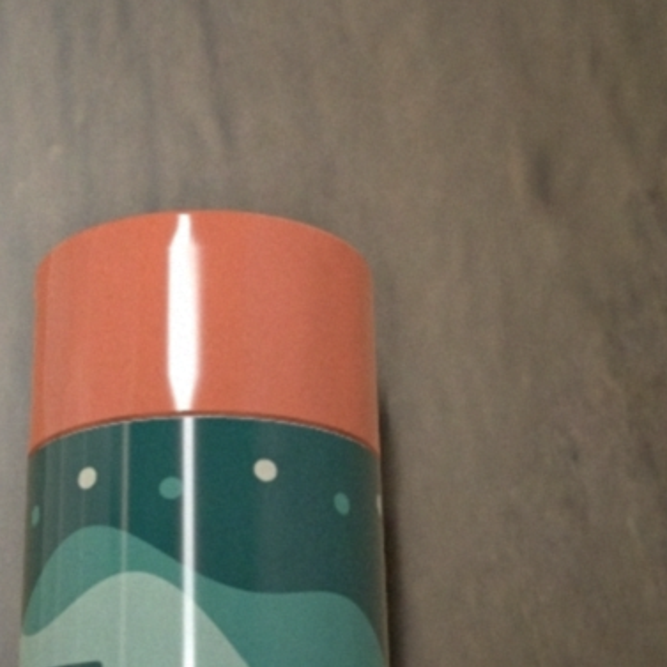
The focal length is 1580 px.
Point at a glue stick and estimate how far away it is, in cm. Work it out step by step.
Location: (186, 370)
Endpoints: (28, 458), (380, 458)
Span in pixels = 380 - 28 = 352 px
Actual span ≈ 2.6 cm
Depth = focal length * actual span / span in pixels = 1580 * 2.6 / 352 = 11.7 cm
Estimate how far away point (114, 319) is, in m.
0.11
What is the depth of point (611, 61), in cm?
14.8
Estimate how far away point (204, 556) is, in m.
0.10
